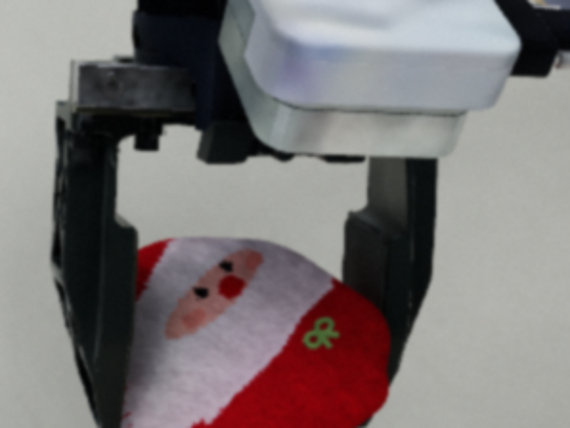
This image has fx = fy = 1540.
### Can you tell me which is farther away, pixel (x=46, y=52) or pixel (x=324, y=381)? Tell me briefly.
Between pixel (x=46, y=52) and pixel (x=324, y=381), the object deeper in the scene is pixel (x=46, y=52).

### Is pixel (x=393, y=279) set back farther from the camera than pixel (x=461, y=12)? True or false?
True

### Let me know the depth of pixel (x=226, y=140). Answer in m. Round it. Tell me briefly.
Pixel (x=226, y=140) is at a depth of 0.33 metres.

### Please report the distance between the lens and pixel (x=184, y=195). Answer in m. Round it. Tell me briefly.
The depth of pixel (x=184, y=195) is 0.50 metres.

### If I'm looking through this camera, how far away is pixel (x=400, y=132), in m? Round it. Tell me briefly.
The distance between the lens and pixel (x=400, y=132) is 0.29 metres.

